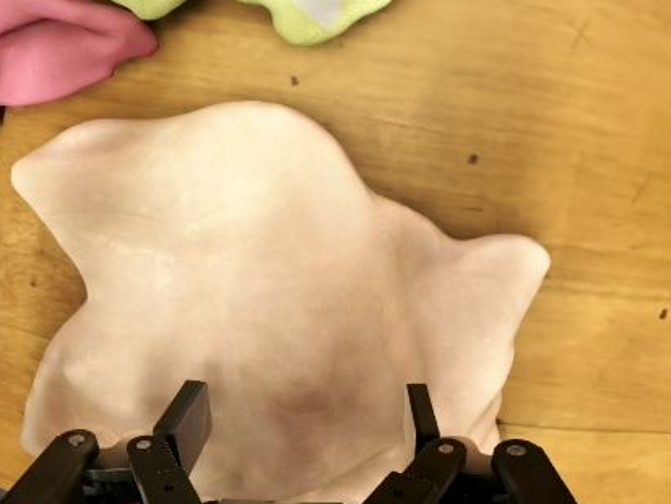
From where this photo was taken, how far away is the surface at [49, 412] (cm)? 24 cm
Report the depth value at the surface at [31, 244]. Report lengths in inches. 11 in
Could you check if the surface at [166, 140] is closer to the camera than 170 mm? no
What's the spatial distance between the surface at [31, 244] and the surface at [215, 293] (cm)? 13 cm
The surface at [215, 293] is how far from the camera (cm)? 22 cm
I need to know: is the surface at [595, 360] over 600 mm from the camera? no
